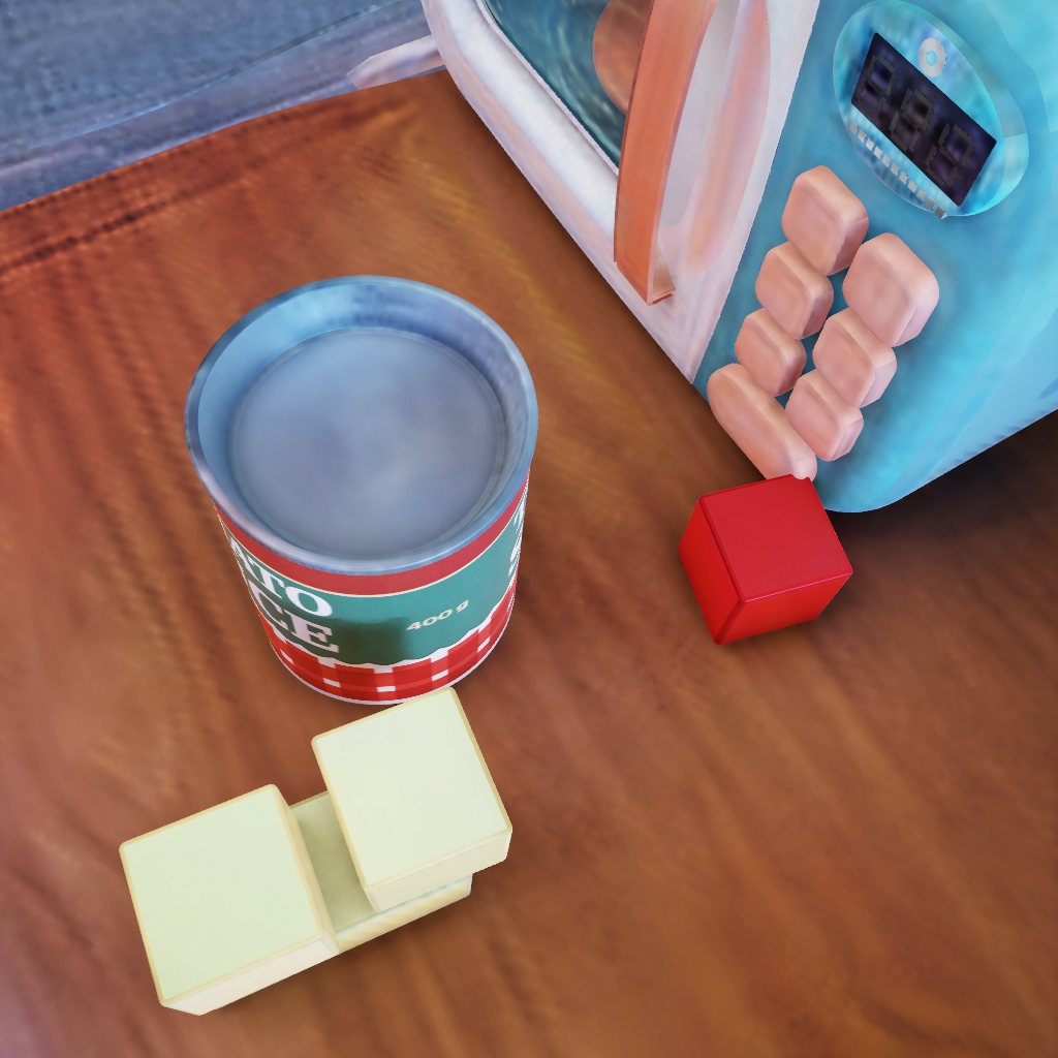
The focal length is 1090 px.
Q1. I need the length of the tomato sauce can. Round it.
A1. Approx. 10 cm

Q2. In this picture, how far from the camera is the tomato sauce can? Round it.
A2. Approx. 22 cm

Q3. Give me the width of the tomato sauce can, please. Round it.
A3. Approx. 6 cm

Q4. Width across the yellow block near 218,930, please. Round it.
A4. Approx. 3 cm

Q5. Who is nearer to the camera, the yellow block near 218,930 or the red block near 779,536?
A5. The yellow block

